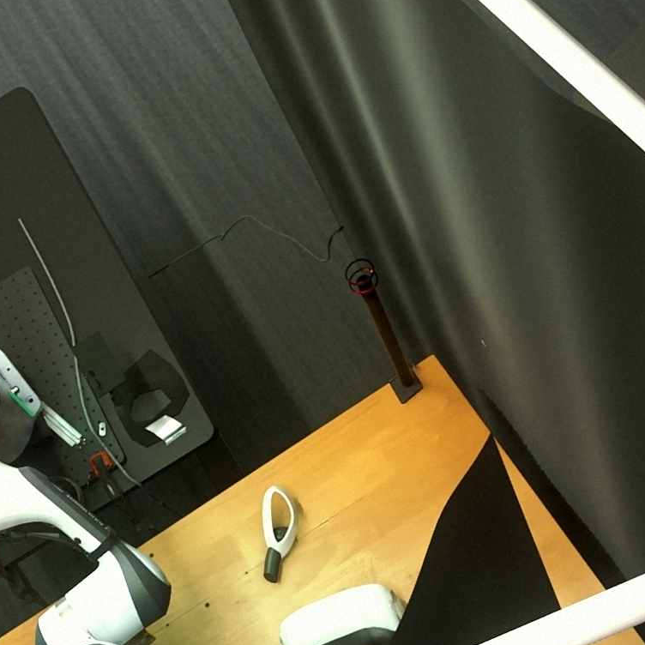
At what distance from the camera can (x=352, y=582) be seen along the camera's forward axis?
7.530 ft

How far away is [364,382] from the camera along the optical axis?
11.221 feet

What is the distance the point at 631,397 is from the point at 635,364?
0.098 metres

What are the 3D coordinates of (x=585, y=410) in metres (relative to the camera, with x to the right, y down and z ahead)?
(0.314, 0.105, 1.791)

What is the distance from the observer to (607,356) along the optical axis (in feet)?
5.001

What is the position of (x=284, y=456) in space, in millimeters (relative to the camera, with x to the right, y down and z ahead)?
(-62, 217, 2421)

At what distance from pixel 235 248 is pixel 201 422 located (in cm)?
122.3

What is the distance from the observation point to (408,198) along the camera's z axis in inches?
78.94

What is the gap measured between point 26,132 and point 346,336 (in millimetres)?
951

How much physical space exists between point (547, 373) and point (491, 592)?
0.726m

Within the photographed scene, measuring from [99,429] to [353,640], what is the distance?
61.7 centimetres

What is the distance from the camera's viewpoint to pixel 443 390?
240.4 centimetres

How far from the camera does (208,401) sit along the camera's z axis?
11.483 ft

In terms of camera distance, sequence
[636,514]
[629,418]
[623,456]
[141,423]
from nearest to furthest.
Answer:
[629,418], [623,456], [636,514], [141,423]

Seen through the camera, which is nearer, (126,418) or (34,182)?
(126,418)

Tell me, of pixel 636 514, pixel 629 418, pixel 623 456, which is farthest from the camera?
pixel 636 514

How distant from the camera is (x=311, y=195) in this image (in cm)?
369.3

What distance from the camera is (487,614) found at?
3.879 ft

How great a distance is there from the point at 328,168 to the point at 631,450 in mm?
773

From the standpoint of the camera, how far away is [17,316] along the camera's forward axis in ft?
8.805

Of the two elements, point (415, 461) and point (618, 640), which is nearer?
point (618, 640)

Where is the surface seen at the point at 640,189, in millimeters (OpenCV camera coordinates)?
(244, -102, 1152)

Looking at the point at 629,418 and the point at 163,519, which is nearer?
the point at 629,418
